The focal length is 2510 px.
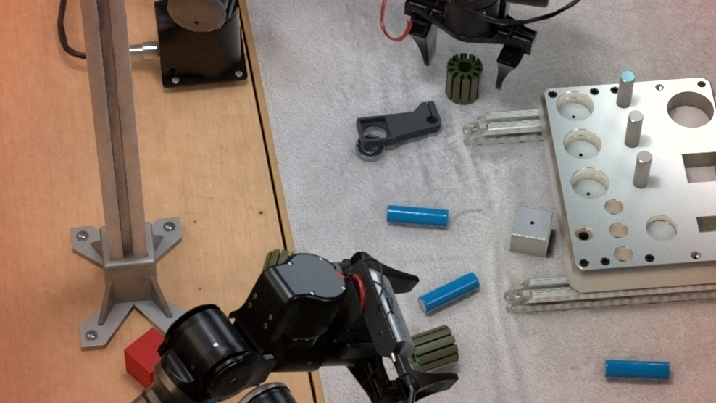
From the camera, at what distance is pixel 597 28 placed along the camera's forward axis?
2.839 m

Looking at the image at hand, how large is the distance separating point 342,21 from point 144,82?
0.776ft

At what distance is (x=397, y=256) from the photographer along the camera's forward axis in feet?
8.684

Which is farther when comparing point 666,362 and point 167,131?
point 167,131

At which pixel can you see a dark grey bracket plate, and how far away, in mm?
(417, 119), 2738 mm

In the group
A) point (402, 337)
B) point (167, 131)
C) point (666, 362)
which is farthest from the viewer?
point (167, 131)

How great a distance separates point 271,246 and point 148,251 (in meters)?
0.157

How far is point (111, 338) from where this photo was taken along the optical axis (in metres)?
2.583

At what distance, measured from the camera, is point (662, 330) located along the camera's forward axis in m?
2.596

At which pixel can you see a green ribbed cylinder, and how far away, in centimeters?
(461, 73), 274.2 centimeters

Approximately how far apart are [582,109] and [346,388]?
0.417 m

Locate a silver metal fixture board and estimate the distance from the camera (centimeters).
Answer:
(660, 196), 261.9 centimeters

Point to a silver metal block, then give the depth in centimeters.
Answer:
[532, 242], 263.1 centimeters

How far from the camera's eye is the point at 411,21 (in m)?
2.685

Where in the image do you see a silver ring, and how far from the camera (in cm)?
(374, 156), 271.4 cm

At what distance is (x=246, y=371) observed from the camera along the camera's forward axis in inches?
84.91

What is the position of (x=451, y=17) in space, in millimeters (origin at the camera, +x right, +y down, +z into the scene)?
(99, -194, 2654)

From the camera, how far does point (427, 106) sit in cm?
275.2

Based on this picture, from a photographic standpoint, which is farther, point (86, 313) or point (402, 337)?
point (86, 313)

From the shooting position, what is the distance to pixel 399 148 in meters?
2.733

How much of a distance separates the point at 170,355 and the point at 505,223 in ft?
1.997

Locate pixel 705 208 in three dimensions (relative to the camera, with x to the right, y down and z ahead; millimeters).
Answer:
(361, 7, 2610)
